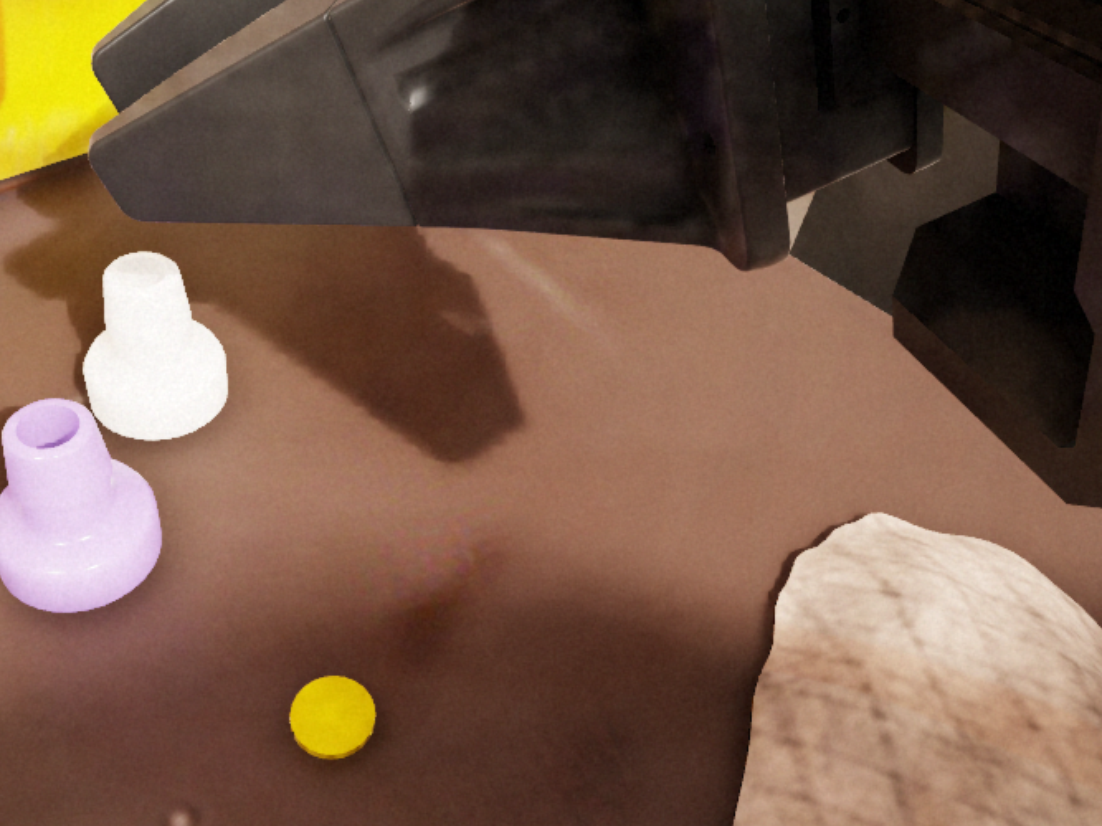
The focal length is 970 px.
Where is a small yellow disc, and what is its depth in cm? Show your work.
Position in the image: (332, 712)
Opposite edges: (332, 675), (332, 759)
Apparent size = 759 - 675 = 84 px
Physical size ≈ 1.2 cm
Depth = focal length · physical size / apparent size = 970 · 1.2 / 84 = 13.9 cm
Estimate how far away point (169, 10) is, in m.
0.134
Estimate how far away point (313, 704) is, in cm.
13.8
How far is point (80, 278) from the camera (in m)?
0.203
